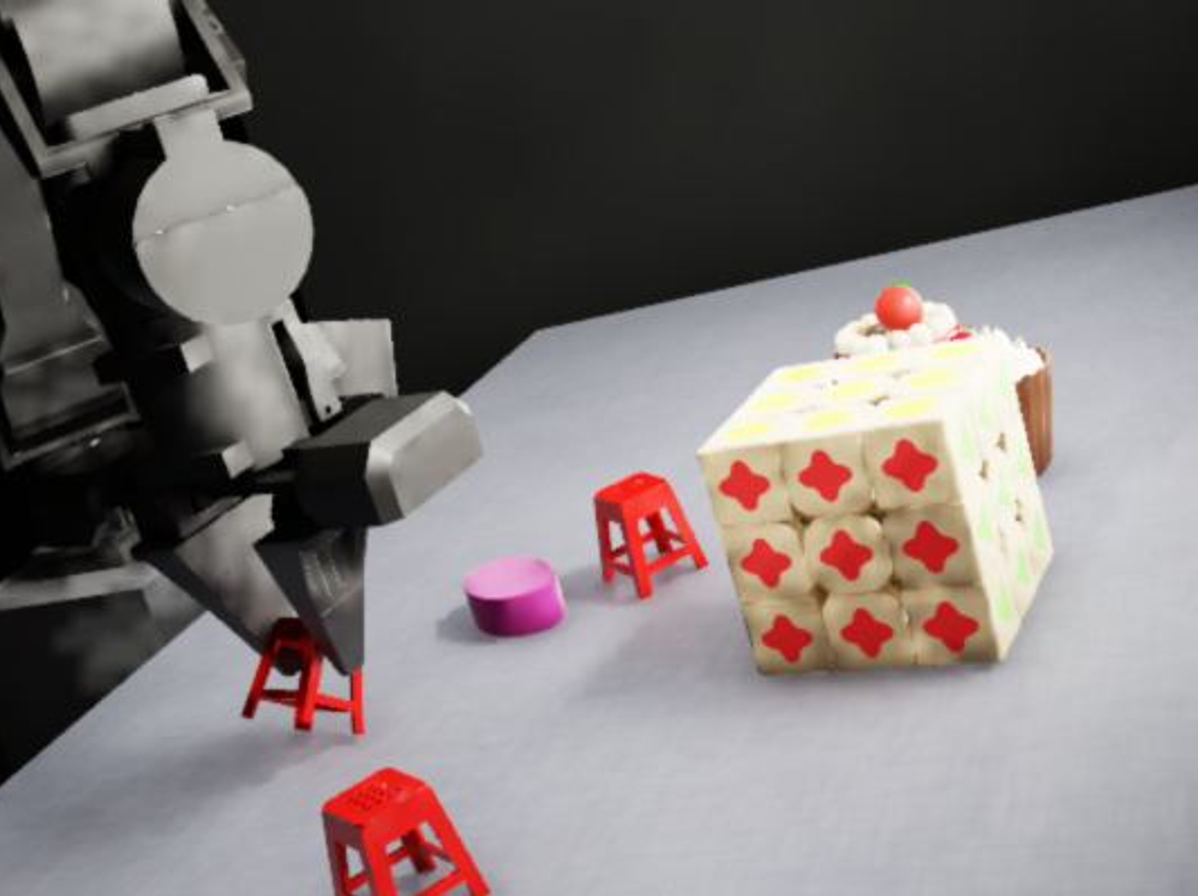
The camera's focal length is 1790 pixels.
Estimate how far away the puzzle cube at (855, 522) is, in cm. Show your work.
True span ≈ 11.6 cm
Opposite edges: (726, 552), (1035, 481)
Span in the image = √((1035 - 726)² + (552 - 481)²) = 317 px
Depth = focal length · true span / span in the image = 1790 · 11.6 / 317 = 65.5 cm
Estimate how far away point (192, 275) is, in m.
0.552
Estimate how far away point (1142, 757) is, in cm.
50.7
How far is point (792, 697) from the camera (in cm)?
61.1
